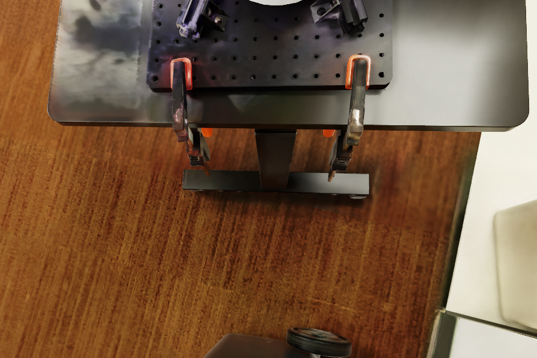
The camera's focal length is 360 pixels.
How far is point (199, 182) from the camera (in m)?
1.21
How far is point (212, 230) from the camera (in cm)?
127.6
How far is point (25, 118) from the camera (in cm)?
142.6
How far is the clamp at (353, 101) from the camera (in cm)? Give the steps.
Real size ≈ 15.0 cm
Opposite edges: (340, 171), (363, 55)
Size in the image = √((363 - 340)² + (171 - 55)²) = 118 px
Depth = focal length · real size / size in the image = 360 · 15.0 / 118 = 45.8 cm
